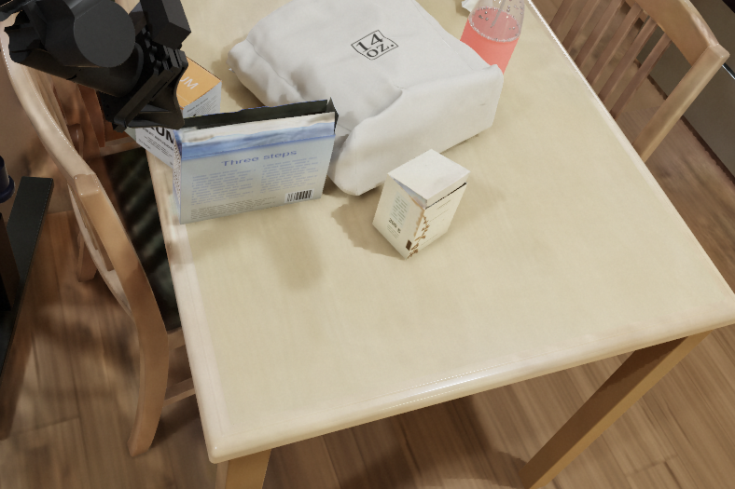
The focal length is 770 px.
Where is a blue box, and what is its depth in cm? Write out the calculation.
Position in the image: (211, 158)
Edges: (173, 172), (332, 149)
Apparent size = √((332 - 173)² + (172 - 149)²) = 161 px
True size ≈ 19.9 cm
Distance from the camera = focal length · true size / apparent size = 770 · 19.9 / 161 = 95.2 cm
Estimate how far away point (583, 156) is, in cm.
121.9
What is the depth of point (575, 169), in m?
1.20
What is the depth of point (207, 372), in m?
0.87
